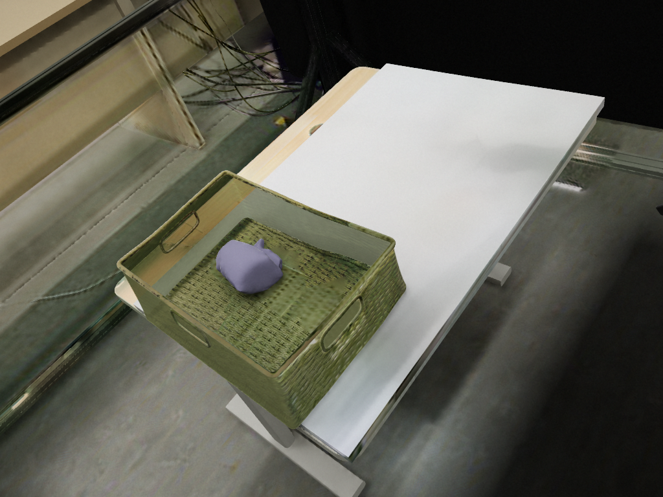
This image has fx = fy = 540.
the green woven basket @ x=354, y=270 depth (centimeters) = 88.0
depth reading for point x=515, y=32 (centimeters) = 180.7
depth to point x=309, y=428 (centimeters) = 71.9
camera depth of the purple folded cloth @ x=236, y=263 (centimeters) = 87.3
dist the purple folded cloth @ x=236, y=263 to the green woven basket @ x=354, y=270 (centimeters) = 19.1
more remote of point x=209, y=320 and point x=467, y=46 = point x=467, y=46
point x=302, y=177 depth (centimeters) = 108.6
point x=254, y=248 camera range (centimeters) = 89.9
